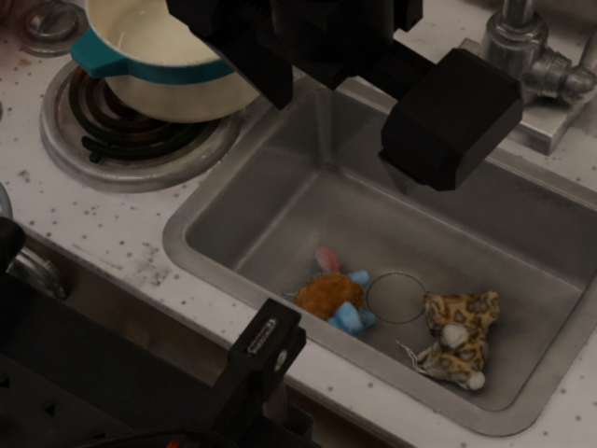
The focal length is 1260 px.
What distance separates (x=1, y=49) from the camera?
87.7 centimetres

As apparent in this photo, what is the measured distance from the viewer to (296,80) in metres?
0.852

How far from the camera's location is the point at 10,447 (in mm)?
521

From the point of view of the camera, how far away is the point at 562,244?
809 millimetres

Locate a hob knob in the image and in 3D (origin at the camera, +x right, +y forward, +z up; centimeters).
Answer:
[42,26], at (-17.6, 86.7, 13.6)

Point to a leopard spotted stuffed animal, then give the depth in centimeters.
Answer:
(478, 312), 78.3 centimeters

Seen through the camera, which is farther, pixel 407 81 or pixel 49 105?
pixel 49 105

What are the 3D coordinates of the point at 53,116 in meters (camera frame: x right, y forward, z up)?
(-0.160, 0.823, 0.070)

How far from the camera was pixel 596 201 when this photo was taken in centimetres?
78.0

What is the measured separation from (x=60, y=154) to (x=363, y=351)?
0.783 feet

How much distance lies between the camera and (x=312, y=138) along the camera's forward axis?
86.6cm

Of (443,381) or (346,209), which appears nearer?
(443,381)

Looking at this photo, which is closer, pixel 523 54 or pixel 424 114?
pixel 424 114

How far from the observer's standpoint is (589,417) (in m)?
0.694

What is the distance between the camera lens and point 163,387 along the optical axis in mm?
550

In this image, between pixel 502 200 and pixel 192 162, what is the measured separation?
201 millimetres

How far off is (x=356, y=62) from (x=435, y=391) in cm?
21.1

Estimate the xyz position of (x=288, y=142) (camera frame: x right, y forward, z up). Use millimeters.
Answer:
(-7, 841, 54)

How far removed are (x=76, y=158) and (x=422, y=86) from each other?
0.302m
